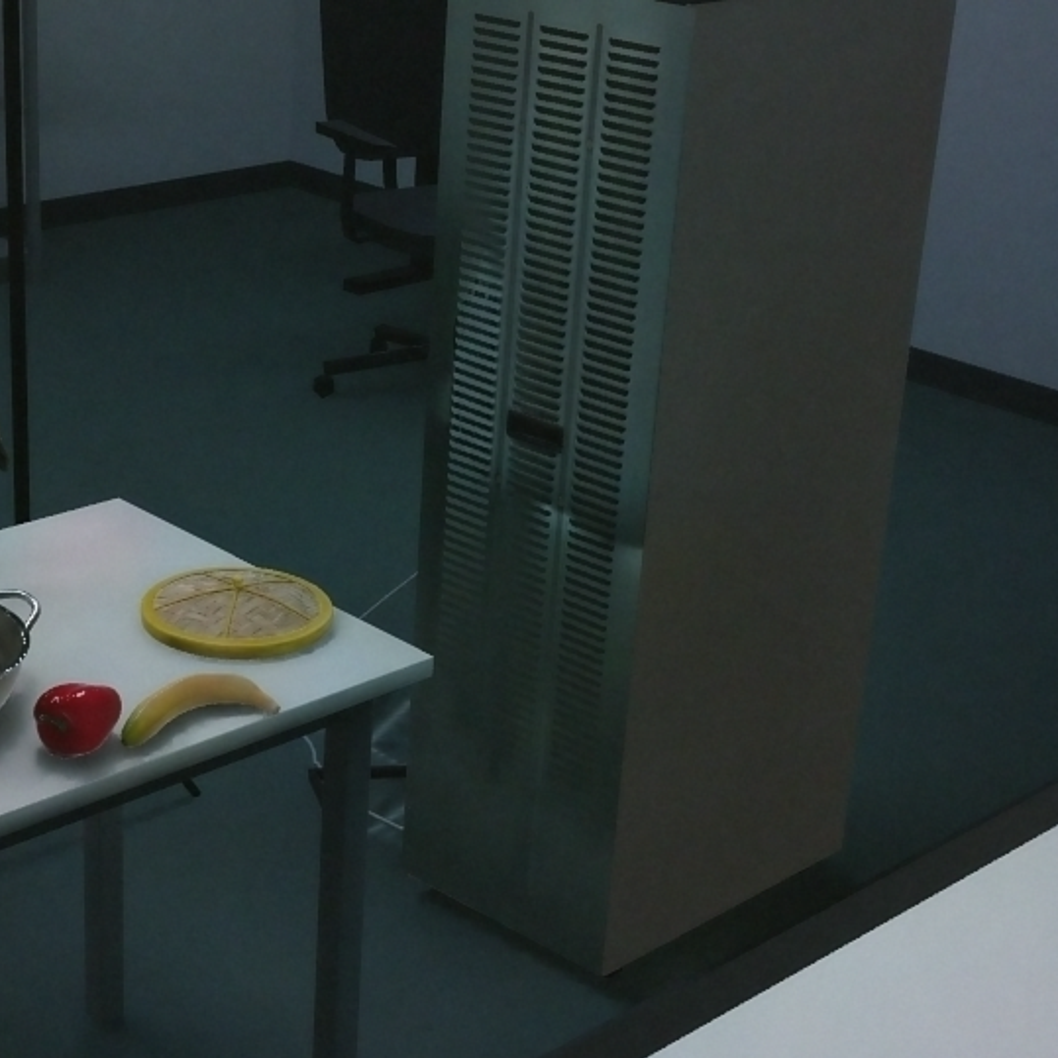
- Would the red bell pepper go between two walls 0.5 feet apart? Return JSON.
- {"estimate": true}
- Looking at this photo, what's the depth of the red bell pepper in feet? Return JSON.
- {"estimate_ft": 7.2}
